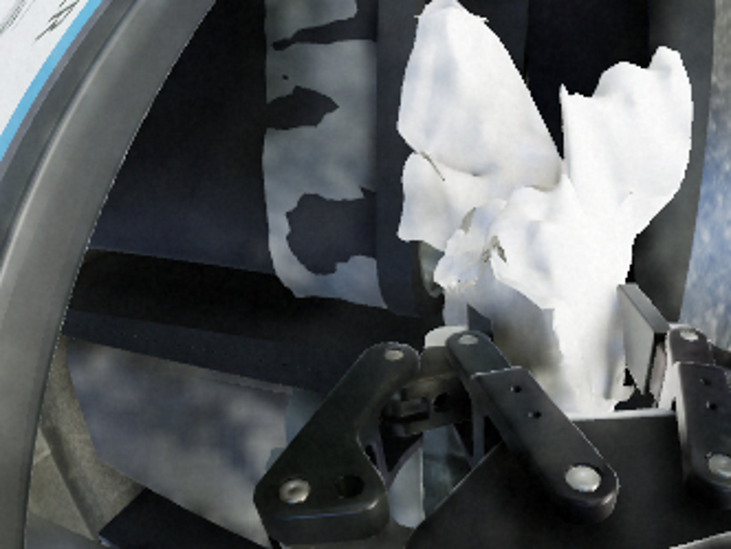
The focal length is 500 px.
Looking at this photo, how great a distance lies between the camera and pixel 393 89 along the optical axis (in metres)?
0.30

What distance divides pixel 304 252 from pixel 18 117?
287mm

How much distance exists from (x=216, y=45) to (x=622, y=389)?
1.282 feet

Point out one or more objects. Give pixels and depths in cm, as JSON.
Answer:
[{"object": "white crumpled tissue", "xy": [540, 298], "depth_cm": 10.9}]

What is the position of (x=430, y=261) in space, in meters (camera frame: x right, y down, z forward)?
(0.060, -0.012, 0.465)

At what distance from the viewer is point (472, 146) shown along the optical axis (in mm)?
200

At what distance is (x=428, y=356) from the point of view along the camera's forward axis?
127 millimetres

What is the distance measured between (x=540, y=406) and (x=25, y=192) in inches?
4.34

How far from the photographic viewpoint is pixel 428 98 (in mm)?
195

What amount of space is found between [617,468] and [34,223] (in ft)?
0.40

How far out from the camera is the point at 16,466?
8.3 cm

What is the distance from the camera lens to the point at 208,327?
0.44 meters

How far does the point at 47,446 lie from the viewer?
2.310 feet

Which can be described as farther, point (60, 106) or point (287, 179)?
point (287, 179)

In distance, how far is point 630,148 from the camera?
16.4 cm

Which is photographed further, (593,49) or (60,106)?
(593,49)

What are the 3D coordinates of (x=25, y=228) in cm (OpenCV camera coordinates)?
(-6.9, -1.2, 8.6)

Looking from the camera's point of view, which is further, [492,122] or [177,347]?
[177,347]
